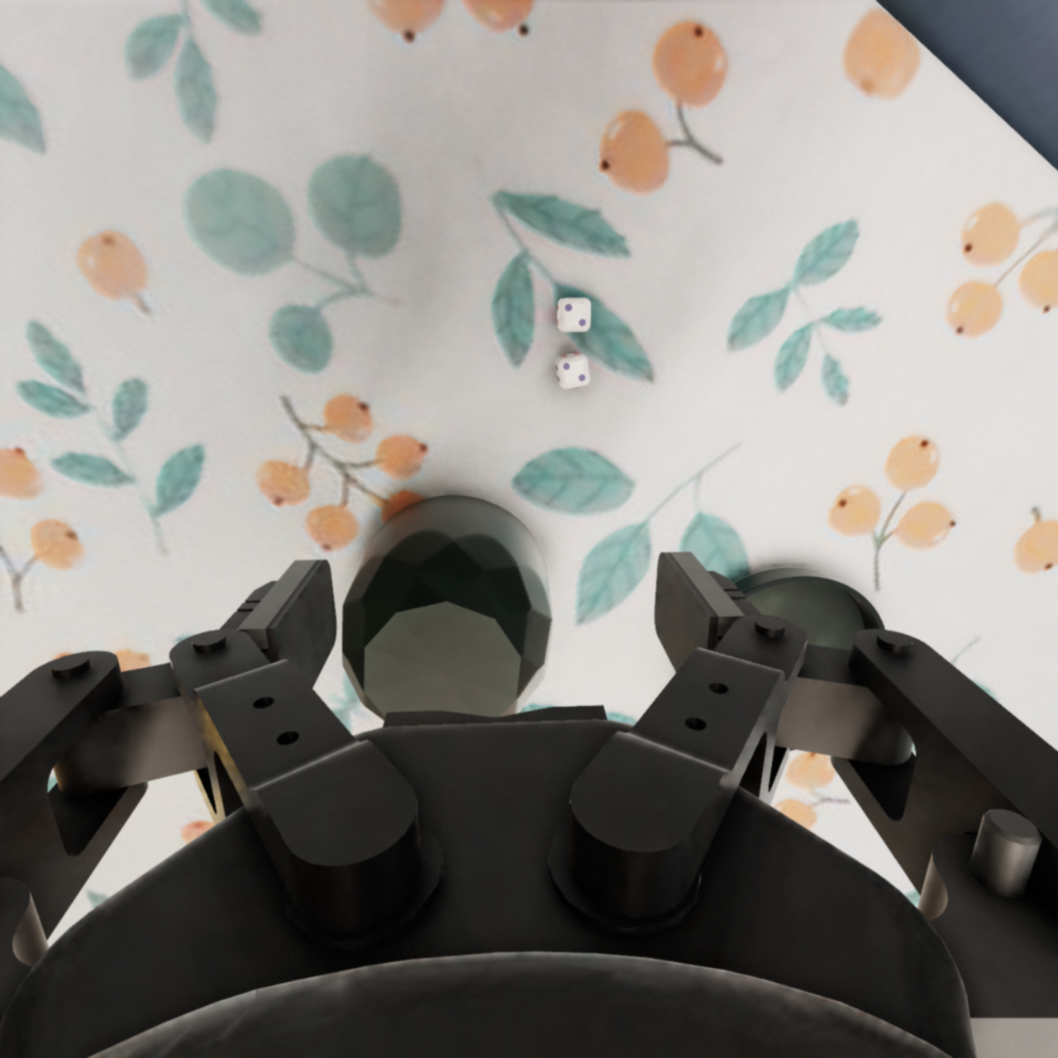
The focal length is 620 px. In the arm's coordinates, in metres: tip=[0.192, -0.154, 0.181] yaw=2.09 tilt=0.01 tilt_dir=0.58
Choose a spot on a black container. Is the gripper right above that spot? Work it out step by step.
Black container: pixel (470, 616)
Where the gripper would land: (496, 487)
Gap right in the picture ≈ -0.007 m
Gap up in the picture ≈ -0.021 m
Picture right, in the arm's axes = (cos(yaw), sin(yaw)) = (cos(2.09), sin(2.09)) = (-0.496, 0.868)
Picture up, in the arm's axes = (-sin(yaw), cos(yaw)) = (-0.868, -0.496)
Move = gap right × picture right + gap up × picture up = -0.007 × (-0.496, 0.868) + (-0.021) × (-0.868, -0.496) = (0.022, 0.004) m
Goal = tip + move = (0.192, -0.154) + (0.022, 0.004) = (0.214, -0.150) m
Distance to move = √(0.022² + 0.004²) = 0.022 m
Lined up (within 0.02 m)? 0.022 ≥ 0.02, so no
